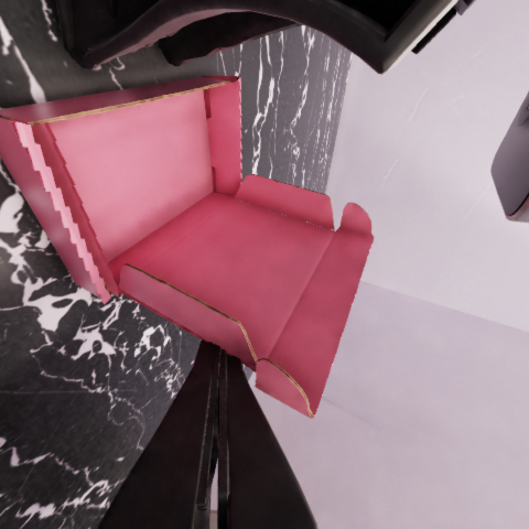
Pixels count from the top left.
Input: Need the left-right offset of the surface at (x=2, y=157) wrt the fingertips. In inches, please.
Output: Left: 3.0 inches.
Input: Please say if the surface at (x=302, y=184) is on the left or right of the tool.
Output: Right.
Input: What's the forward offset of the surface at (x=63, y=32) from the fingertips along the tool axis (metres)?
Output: ~0.035 metres.
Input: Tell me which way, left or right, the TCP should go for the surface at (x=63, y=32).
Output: Left.
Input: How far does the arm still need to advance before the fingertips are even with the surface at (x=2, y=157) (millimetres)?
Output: ~9 millimetres.
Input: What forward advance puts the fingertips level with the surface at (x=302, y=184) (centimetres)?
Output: ~36.7 centimetres.
